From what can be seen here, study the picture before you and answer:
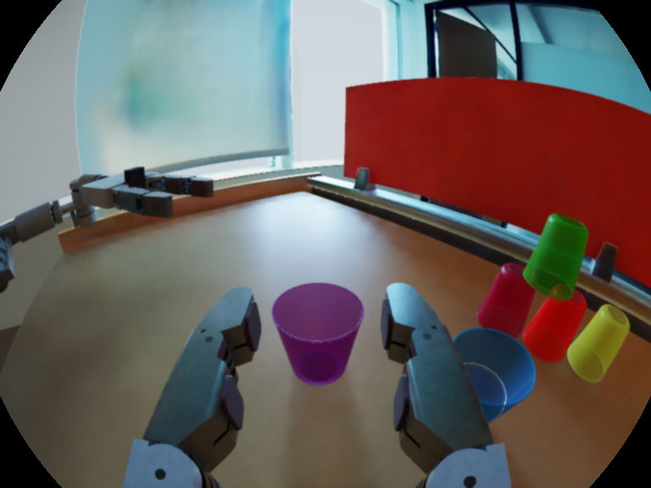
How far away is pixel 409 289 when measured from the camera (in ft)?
0.548

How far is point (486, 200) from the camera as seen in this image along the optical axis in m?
0.464

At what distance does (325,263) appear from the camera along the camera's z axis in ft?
1.462

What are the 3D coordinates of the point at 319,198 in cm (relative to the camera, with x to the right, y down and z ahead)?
(-2.2, -15.7, 85.0)

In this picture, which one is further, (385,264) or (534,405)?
(385,264)

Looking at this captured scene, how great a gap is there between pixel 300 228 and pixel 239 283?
0.251 metres

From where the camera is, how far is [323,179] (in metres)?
0.921

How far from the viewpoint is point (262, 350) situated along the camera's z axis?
26.0 centimetres

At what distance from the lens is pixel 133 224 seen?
0.606 m

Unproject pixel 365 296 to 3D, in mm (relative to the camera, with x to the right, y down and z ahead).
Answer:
(59, 78, 355)

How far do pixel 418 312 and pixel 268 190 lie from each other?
81.6 centimetres

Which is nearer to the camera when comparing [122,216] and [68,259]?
[68,259]

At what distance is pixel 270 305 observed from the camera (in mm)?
335

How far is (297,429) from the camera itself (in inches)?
6.87

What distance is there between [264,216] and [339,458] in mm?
616

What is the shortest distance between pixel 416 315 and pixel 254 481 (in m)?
0.181

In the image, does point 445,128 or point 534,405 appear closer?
point 534,405
